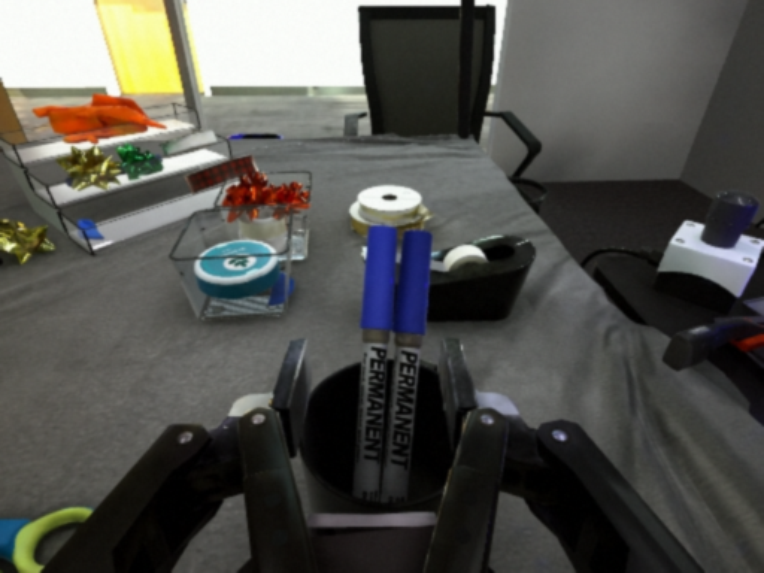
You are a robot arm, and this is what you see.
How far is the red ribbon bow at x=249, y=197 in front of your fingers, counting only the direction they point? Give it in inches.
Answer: The red ribbon bow at x=249, y=197: 12.9 in.
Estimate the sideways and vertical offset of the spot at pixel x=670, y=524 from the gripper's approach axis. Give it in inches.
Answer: To line the gripper up with the spot at pixel x=670, y=524 in its own frame, it should move 6.8 in to the right and 5.6 in down.
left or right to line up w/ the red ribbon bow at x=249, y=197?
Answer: The red ribbon bow at x=249, y=197? left.
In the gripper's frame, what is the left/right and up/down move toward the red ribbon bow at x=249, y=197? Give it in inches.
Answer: The sideways and vertical offset from the gripper's axis to the red ribbon bow at x=249, y=197 is 5.5 in to the left and 1.4 in down.
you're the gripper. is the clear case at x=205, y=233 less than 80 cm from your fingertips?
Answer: yes
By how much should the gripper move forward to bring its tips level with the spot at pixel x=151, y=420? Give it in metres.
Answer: 0.108 m along the approach axis.
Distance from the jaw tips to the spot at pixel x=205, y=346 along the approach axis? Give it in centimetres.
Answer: 18.9 cm ahead.
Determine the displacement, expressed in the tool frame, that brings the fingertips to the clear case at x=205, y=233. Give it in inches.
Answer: It's 7.1 in to the left, 2.6 in down and 11.7 in forward.
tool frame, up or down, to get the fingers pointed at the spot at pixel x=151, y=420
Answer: In the gripper frame, pointing straight at the spot at pixel x=151, y=420 requires the gripper to move down.
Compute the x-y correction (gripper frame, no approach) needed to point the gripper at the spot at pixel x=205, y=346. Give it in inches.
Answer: In the gripper's own frame, pointing the fingers straight at the spot at pixel x=205, y=346 calls for a shift of 6.1 in to the left and 5.2 in down.
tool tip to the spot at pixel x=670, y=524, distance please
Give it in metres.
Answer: It measures 0.226 m.
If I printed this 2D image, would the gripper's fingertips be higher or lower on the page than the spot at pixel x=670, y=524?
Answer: In the 2D image, the gripper's fingertips appear higher than the spot at pixel x=670, y=524.
